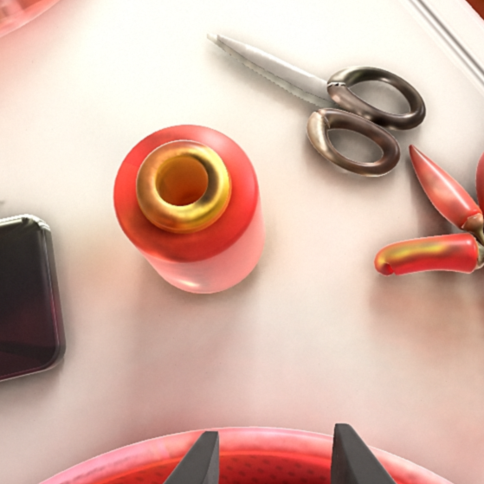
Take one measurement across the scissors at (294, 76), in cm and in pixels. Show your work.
Real size ≈ 11.1 cm
Edges: (232, 39), (393, 136)
Size in the image = sqrt((393 - 232)^2 + (136 - 39)^2) = 188 px
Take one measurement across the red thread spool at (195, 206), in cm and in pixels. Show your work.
Real size ≈ 5.5 cm
Edges: (141, 253), (250, 159)
Size in the image = sqrt((250 - 141)^2 + (253 - 159)^2) = 144 px
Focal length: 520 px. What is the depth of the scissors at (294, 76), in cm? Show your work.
Distance from the camera = focal length * real size / size in the image = 520 * 11.1 / 188 = 30.7 cm
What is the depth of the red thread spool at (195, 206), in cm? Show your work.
Distance from the camera = focal length * real size / size in the image = 520 * 5.5 / 144 = 19.9 cm
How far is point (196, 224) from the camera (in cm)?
18.8
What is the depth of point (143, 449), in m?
0.21
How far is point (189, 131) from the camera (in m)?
0.20
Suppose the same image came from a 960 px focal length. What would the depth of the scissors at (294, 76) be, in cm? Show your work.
Distance from the camera = focal length * real size / size in the image = 960 * 11.1 / 188 = 56.7 cm
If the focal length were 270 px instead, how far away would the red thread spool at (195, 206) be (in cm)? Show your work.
Distance from the camera = focal length * real size / size in the image = 270 * 5.5 / 144 = 10.3 cm
